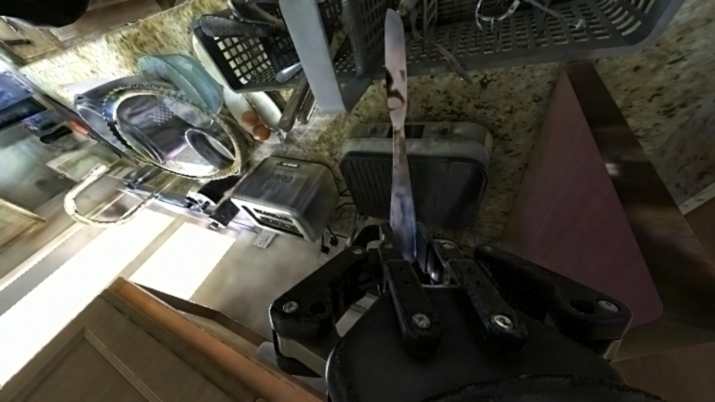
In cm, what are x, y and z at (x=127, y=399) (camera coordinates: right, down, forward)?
(-31.9, 27.5, 29.2)

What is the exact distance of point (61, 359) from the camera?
13.69 inches

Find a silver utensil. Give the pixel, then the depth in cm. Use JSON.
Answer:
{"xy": [399, 227], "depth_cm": 15.2}

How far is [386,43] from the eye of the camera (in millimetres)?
195

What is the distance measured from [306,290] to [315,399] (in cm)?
27.3

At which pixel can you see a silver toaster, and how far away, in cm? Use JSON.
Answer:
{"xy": [279, 184], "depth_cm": 59.7}

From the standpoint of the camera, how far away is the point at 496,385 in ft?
0.11

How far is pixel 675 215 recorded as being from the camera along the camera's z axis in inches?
5.42

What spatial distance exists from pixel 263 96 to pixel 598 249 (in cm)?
61.9

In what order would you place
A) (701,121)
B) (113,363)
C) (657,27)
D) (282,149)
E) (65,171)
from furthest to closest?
(65,171)
(282,149)
(113,363)
(701,121)
(657,27)

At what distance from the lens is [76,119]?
1109mm

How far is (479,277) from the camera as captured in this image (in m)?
0.09

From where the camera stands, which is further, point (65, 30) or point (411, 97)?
point (65, 30)

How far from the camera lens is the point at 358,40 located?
23.4cm

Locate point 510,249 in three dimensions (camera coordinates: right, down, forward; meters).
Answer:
(0.352, 0.112, 0.486)

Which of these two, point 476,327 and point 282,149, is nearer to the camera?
point 476,327

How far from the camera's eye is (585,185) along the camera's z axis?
20.1cm

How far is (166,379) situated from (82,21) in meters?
1.80

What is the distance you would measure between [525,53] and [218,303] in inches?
36.35
